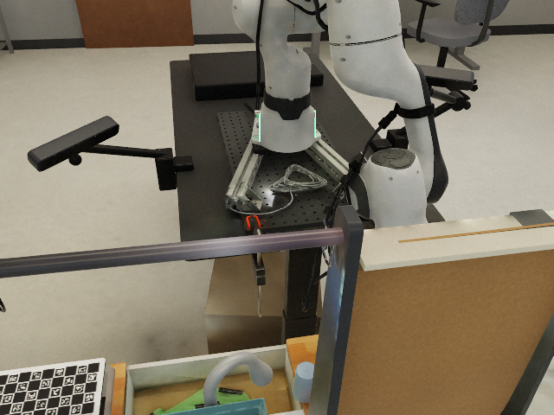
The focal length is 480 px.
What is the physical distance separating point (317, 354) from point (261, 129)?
673 millimetres

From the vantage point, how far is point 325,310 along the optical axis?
0.628m

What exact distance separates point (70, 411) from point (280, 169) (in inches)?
28.36

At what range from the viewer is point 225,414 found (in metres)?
0.709

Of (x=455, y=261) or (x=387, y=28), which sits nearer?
(x=455, y=261)

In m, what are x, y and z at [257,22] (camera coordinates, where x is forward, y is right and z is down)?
(1.033, -0.042, -0.398)

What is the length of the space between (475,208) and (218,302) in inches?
59.21

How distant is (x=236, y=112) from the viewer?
5.007 feet

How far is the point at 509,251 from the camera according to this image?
1.783 feet

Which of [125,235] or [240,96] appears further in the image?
[125,235]

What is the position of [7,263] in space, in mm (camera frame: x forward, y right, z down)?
(458, -257, 53)

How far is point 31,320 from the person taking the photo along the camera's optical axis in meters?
1.761

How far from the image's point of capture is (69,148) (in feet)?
2.820

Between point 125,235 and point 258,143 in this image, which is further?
point 125,235

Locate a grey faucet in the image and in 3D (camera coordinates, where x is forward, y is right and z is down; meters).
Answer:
(260, 372), at (0.759, -0.025, 0.261)

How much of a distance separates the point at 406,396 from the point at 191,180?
734 mm

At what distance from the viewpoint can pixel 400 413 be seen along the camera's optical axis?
2.538 feet

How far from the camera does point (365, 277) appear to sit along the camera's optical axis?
56.8 cm
